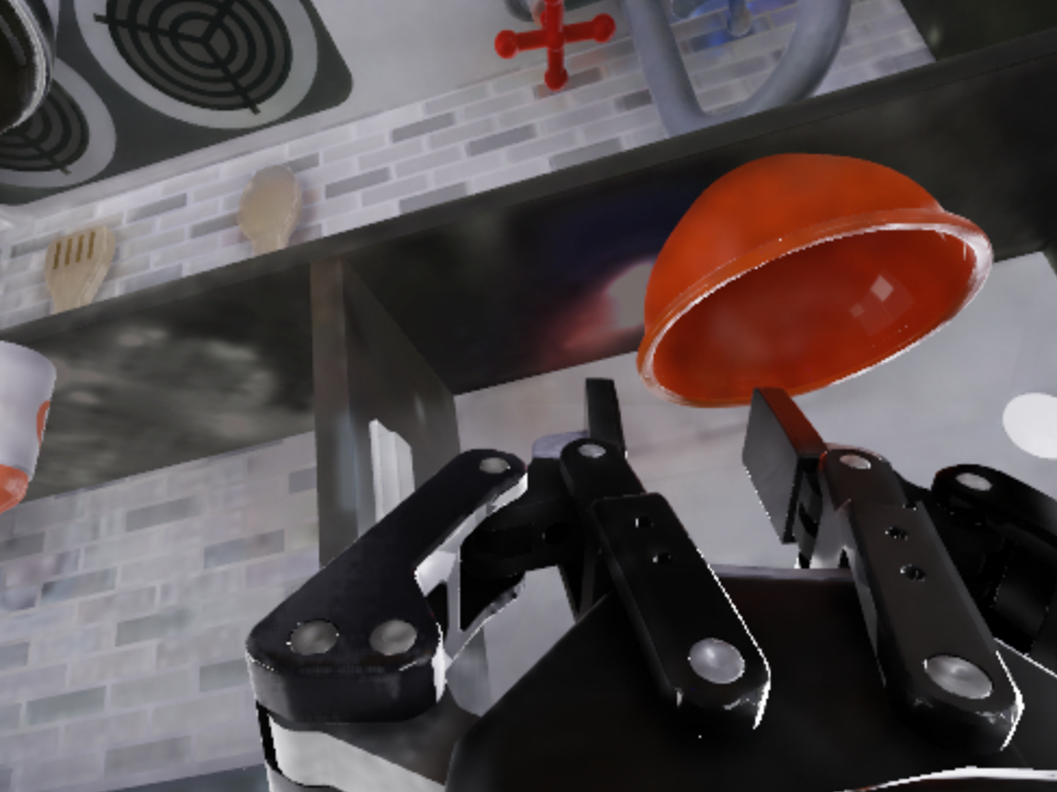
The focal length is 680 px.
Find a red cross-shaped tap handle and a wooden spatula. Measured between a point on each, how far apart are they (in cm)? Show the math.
Red cross-shaped tap handle: at (556, 33), depth ~ 33.1 cm
Wooden spatula: at (83, 259), depth ~ 42.4 cm
Offset in the image plane ~ 30.4 cm
Depth offset = 42.4 - 33.1 = 9.3 cm
Distance = sqrt(offset in the image plane**2 + depth offset**2) = sqrt(30.4**2 + 9.3**2) = 31.8 cm
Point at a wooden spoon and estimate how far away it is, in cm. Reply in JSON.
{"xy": [274, 192], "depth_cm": 41.2}
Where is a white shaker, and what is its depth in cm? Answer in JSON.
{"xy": [11, 404], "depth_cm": 23.7}
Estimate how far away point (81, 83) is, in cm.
38.1
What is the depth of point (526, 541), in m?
0.126
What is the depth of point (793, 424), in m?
0.146
